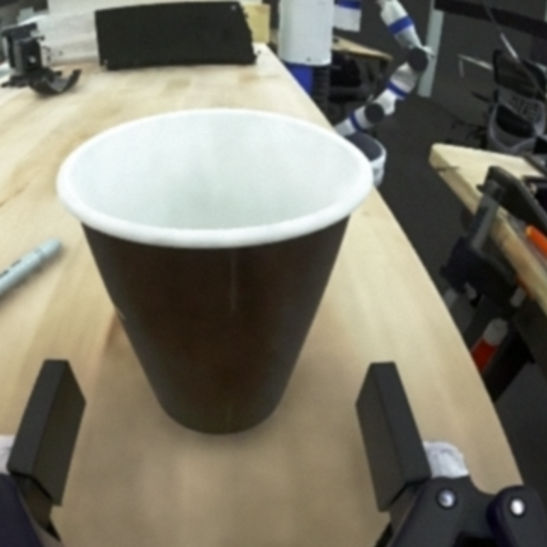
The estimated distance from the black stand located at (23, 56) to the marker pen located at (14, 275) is 778 millimeters.
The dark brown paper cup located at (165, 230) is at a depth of 74 millimeters.
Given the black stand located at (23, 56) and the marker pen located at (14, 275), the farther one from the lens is the black stand.
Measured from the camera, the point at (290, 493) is 135 millimeters away.
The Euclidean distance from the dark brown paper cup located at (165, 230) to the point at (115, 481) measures 113 millimeters.
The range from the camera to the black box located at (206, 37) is 721 millimeters.
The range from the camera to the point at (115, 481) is 130 millimeters.
